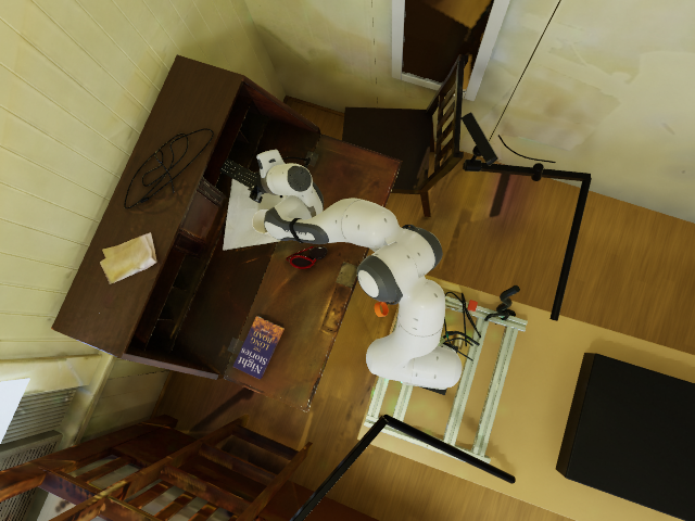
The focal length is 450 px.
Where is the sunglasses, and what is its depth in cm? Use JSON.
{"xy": [320, 252], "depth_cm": 162.9}
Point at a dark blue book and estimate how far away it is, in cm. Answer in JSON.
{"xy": [257, 361], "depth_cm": 155.9}
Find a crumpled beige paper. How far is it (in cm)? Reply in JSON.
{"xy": [130, 251], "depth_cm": 143.1}
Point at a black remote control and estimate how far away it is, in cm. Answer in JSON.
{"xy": [236, 173], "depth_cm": 151.0}
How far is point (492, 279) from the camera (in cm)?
236.1
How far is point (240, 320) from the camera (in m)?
1.616
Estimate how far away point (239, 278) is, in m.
1.642
